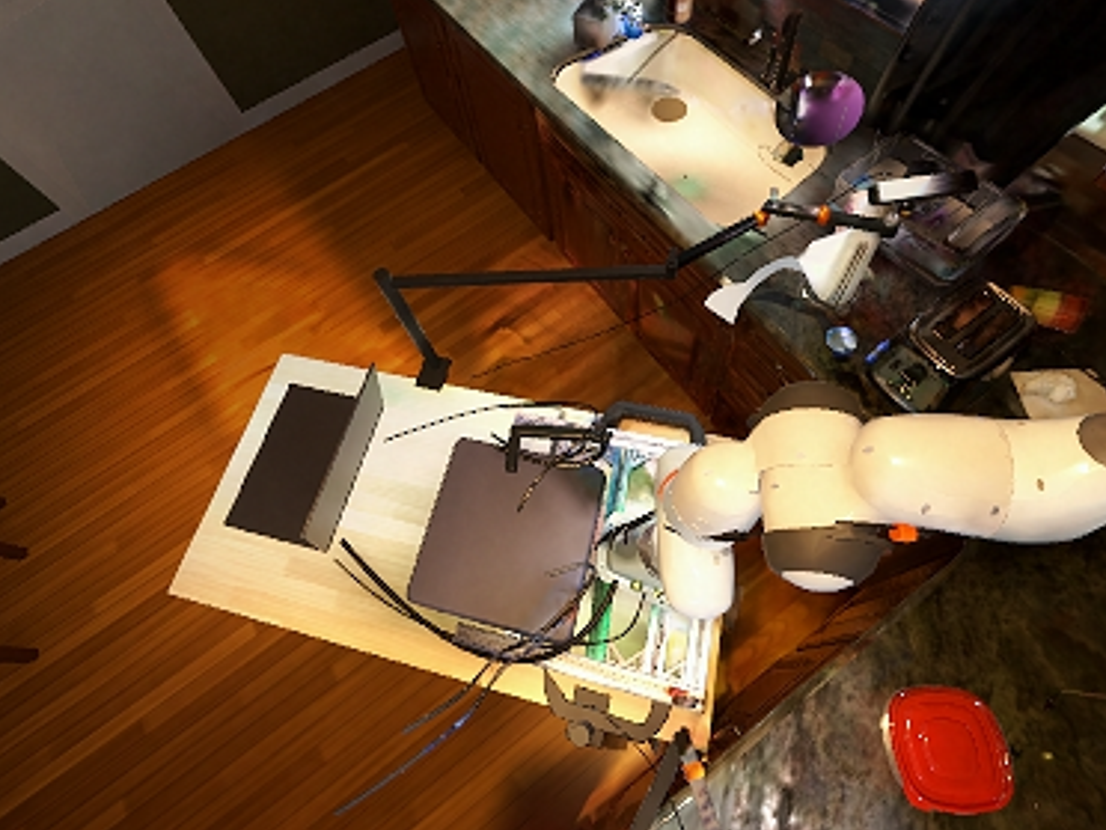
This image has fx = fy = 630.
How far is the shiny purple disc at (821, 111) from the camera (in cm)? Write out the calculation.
Physical size ~ 17.7 cm
Endpoints: (793, 83), (846, 136)
Size in pixels = sqrt((846 - 793)**2 + (136 - 83)**2) = 75 px
Distance from the camera = focal length * physical size / size in pixels = 630 * 17.7 / 75 = 148.7 cm
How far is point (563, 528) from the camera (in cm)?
131.8
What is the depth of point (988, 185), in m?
1.383
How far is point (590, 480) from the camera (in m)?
1.361
